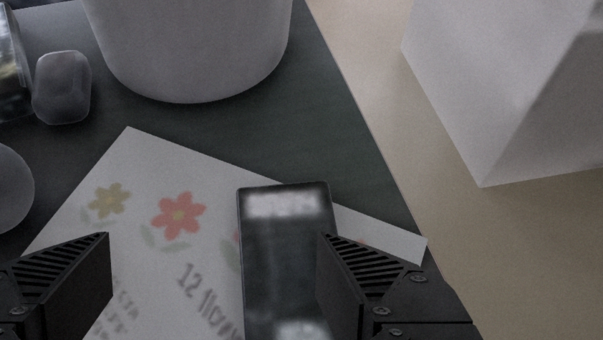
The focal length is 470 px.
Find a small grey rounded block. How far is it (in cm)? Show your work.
Pixel: (69, 72)
Opposite edges: (32, 87), (90, 87)
Apparent span = 90 - 32 = 58 px
Physical span: about 3.9 cm
Depth = focal length * physical span / apparent span = 470 * 3.9 / 58 = 31.6 cm
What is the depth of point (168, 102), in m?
0.340
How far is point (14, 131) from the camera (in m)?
0.338
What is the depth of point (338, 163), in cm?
31.0
